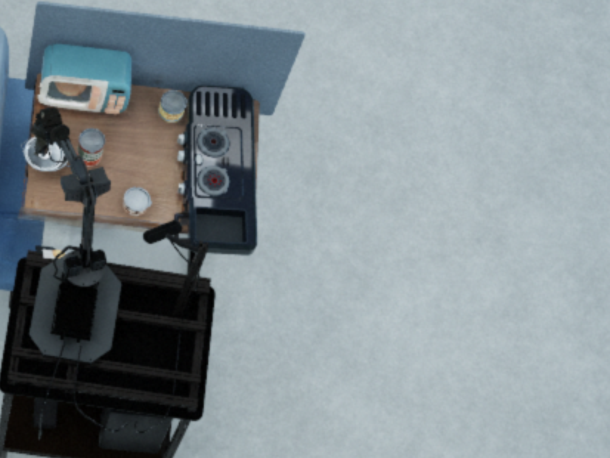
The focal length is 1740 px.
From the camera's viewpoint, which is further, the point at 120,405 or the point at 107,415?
the point at 107,415

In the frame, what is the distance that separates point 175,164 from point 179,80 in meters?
0.239

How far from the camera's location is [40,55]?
14.428 ft

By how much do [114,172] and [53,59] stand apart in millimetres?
321

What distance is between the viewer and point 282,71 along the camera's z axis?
175.86 inches

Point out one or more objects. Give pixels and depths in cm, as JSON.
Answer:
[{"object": "dark toy stove", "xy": [229, 212], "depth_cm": 436.4}, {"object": "teal toy microwave", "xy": [76, 83], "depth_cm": 430.0}]

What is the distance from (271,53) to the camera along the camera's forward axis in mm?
4387

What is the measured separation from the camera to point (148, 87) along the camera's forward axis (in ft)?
14.763

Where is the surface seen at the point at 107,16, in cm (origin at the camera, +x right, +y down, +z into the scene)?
(-48.3, -51.8, 423.2)

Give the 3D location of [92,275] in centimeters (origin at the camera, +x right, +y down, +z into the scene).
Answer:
(-51.0, 11.2, 416.3)

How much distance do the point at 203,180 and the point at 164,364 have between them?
0.471 m

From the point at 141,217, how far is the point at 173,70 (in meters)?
0.406

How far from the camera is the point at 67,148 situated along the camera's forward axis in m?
4.028

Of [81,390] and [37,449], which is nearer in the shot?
[81,390]

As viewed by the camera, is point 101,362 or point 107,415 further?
point 107,415

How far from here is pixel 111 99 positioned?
4.359 metres

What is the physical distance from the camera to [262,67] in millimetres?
4447

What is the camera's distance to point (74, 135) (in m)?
4.397
